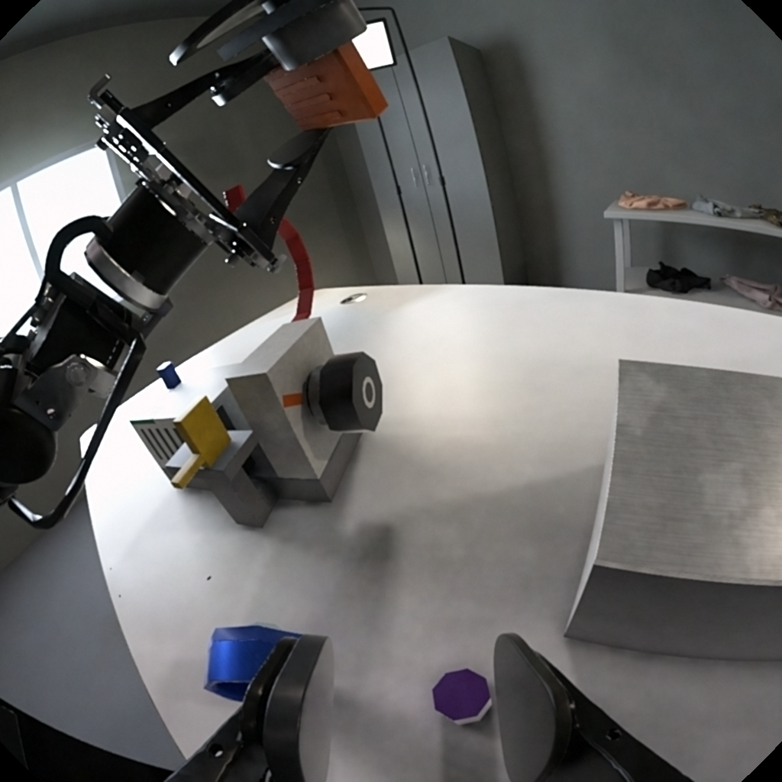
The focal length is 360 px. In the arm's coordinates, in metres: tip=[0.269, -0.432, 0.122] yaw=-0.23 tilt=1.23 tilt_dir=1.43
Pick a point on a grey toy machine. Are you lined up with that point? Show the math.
Grey toy machine: at (216, 441)
Where the gripper would land if lowered straight down: (446, 691)
Offset right in the picture ≈ -0.130 m
Offset up in the picture ≈ 0.138 m
Picture right, in the arm's axes = (cos(yaw), sin(yaw)) = (cos(-0.23), sin(-0.23)) = (0.974, -0.228)
Picture up, in the arm's axes = (-sin(yaw), cos(yaw)) = (0.228, 0.974)
Move = offset right × picture right + offset up × picture up = -0.130 × (0.974, -0.228) + 0.138 × (0.228, 0.974) = (-0.095, 0.164) m
Goal = tip + move = (0.269, -0.432) + (-0.095, 0.164) = (0.174, -0.268) m
Distance to move = √((-0.095)² + 0.164²) = 0.190 m
Lined up (within 0.02 m)? 0.190 ≥ 0.02, so no
